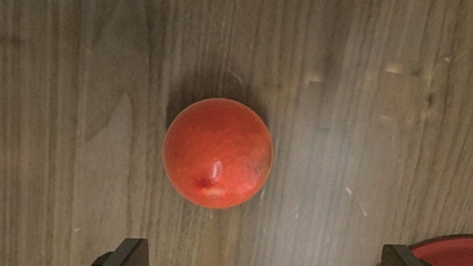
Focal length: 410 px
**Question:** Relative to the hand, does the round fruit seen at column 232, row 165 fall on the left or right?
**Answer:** left

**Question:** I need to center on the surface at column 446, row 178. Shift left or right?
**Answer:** right

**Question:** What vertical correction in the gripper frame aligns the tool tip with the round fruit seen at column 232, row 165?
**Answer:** up: 0.026m

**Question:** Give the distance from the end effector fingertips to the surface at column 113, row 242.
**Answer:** approx. 0.150m

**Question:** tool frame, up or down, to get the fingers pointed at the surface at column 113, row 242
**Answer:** down

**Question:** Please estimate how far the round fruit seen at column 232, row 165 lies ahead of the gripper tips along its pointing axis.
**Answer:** approx. 0.048m

